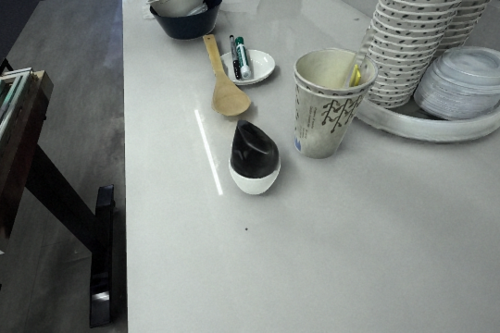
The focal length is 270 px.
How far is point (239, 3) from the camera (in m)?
0.798
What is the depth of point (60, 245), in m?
1.302
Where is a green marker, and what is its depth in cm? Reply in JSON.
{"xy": [245, 66], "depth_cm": 51.6}
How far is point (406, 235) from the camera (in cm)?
30.0
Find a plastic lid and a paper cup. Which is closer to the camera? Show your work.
Plastic lid: pixel (483, 73), depth: about 34.4 cm
Paper cup: pixel (332, 108), depth: about 30.7 cm
Depths: 30.7 < 34.4
Closer to the camera: paper cup
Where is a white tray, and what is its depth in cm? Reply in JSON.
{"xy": [407, 121], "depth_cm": 37.4}
